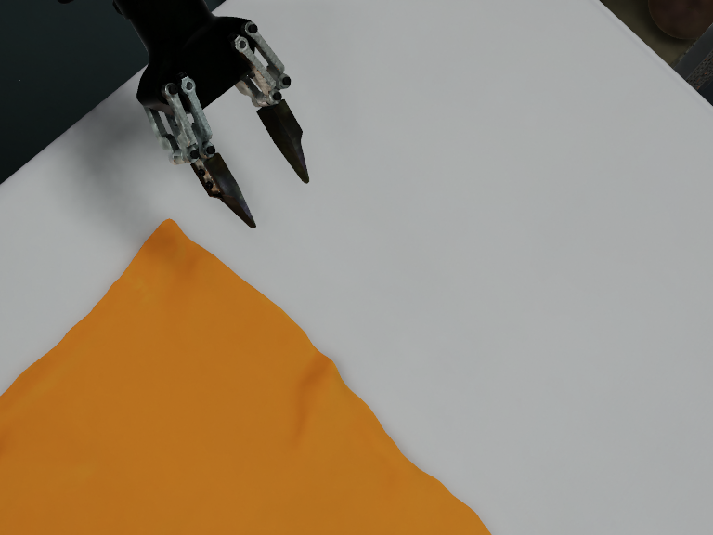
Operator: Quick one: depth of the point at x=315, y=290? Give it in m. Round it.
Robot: 1.4 metres
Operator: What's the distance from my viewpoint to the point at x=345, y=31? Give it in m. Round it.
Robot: 1.5 metres
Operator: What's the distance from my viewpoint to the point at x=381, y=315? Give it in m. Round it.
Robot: 1.4 metres
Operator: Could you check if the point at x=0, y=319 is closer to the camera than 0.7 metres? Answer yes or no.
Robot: no
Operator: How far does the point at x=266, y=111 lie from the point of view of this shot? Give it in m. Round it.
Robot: 1.3 metres
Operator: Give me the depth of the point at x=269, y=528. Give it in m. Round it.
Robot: 1.3 metres
